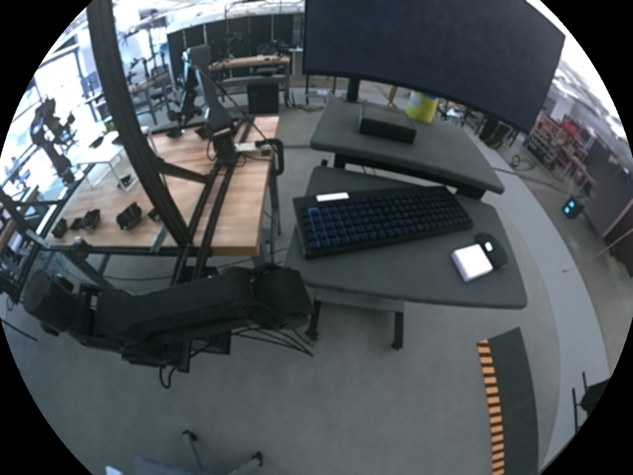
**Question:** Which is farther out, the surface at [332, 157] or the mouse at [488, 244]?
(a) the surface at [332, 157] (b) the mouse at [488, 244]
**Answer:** (a)

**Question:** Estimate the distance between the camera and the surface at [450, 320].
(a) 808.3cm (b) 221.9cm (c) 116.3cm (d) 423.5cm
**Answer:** (c)

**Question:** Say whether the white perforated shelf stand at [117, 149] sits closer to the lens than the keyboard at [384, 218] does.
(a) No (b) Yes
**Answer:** (a)

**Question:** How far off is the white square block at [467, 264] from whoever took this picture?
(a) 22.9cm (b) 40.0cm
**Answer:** (b)

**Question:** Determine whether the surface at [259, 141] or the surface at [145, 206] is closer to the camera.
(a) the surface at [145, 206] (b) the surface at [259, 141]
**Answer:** (a)

